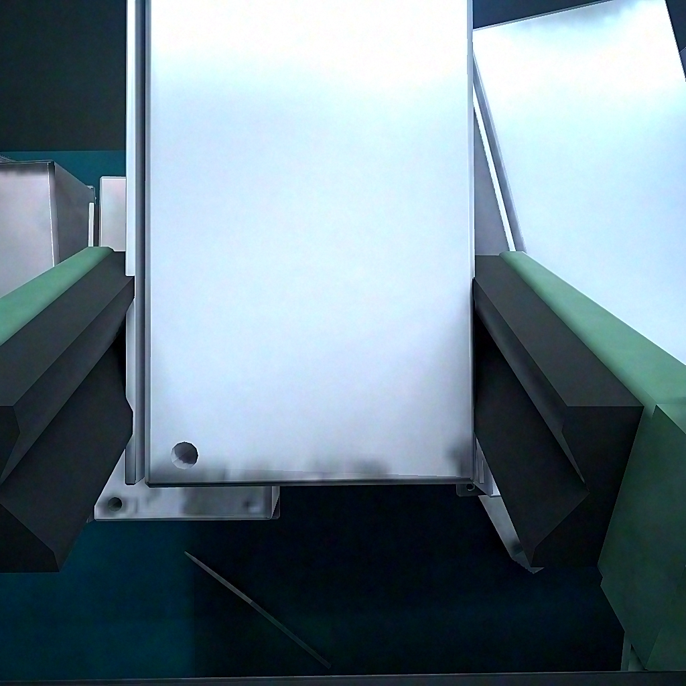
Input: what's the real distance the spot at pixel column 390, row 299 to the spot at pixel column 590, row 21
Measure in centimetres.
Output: About 10.2 centimetres, straight-line.
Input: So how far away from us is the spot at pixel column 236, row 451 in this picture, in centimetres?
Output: Around 8.4 centimetres.
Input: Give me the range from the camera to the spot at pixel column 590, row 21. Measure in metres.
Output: Depth: 0.136 metres.
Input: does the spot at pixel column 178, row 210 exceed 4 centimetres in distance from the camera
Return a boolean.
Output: True
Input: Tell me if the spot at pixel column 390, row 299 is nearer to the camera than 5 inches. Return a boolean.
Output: True
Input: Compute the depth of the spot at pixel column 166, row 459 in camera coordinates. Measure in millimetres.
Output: Roughly 84 millimetres from the viewpoint.
